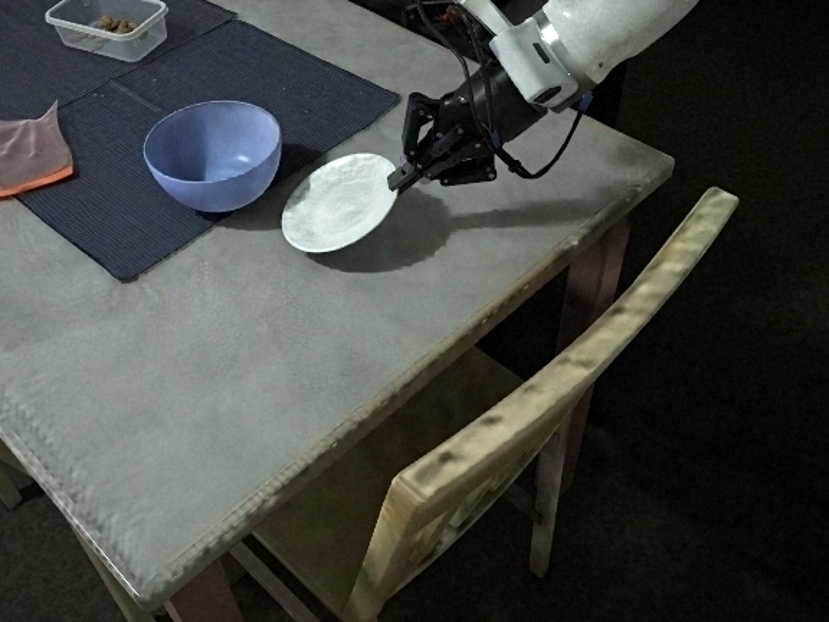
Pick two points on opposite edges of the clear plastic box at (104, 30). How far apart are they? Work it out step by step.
Physical size ≈ 15.0 cm
Edges: (57, 30), (166, 30)
Apparent size = 166 - 57 = 109 px
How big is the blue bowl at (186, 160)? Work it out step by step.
Physical size ≈ 14.8 cm
Edges: (143, 156), (280, 156)
Apparent size = 280 - 143 = 137 px
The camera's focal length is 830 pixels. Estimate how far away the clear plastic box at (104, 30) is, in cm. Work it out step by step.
Distance = focal length * physical size / apparent size = 830 * 15.0 / 109 = 114.2 cm
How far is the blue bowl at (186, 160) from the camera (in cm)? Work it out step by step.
Distance = focal length * physical size / apparent size = 830 * 14.8 / 137 = 89.7 cm
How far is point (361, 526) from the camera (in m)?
1.02
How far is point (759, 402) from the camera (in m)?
1.67
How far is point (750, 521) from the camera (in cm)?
149.6
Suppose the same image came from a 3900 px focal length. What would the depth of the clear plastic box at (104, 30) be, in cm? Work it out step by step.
Distance = focal length * physical size / apparent size = 3900 * 15.0 / 109 = 536.7 cm
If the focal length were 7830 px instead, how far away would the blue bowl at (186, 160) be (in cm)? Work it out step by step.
Distance = focal length * physical size / apparent size = 7830 * 14.8 / 137 = 845.9 cm
